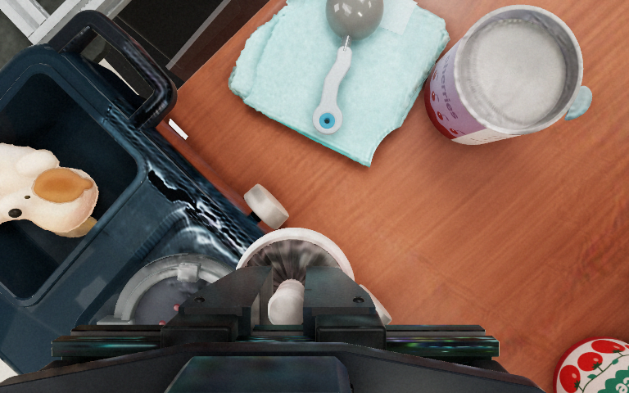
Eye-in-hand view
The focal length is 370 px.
pixel (620, 322) compared to the grey round utensil seen at (362, 15), nearer: grey round utensil seen at (362, 15)
measured depth of pixel (1, 250) (cm): 22
the purple can seen at (444, 116) depth value (cm): 22
estimated depth of pixel (60, 307) (cm): 20
